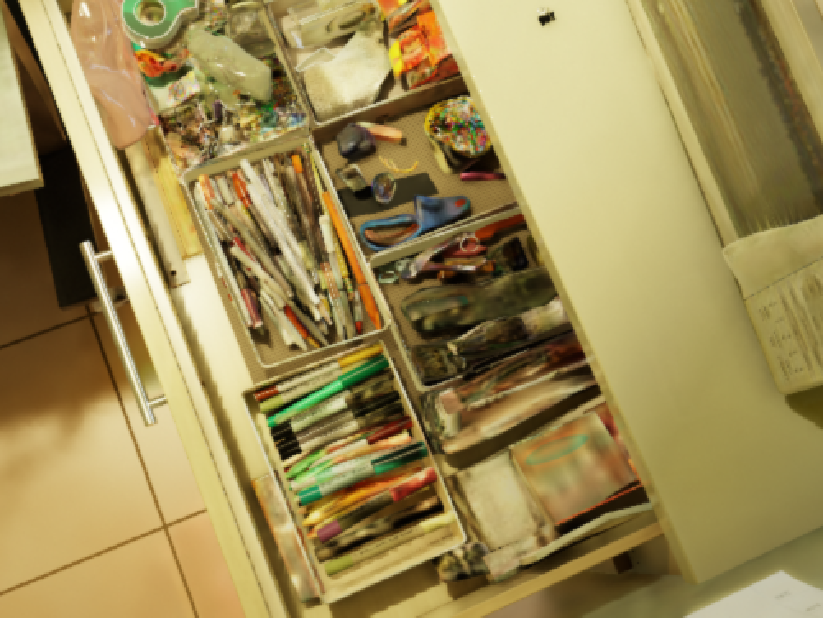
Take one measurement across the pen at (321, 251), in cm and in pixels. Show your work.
Real size ~ 19.3 cm
Endpoints: (293, 156), (343, 325)
Size in pixels = sqrt((343 - 293)**2 + (325 - 156)**2) = 176 px
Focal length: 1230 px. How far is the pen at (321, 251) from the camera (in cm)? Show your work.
Depth = focal length * real size / size in pixels = 1230 * 19.3 / 176 = 134.9 cm
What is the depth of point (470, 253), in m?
1.343
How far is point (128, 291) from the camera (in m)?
1.133
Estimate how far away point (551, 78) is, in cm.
120.2
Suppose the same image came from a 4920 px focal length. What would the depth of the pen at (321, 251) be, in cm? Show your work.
Depth = focal length * real size / size in pixels = 4920 * 19.3 / 176 = 539.5 cm
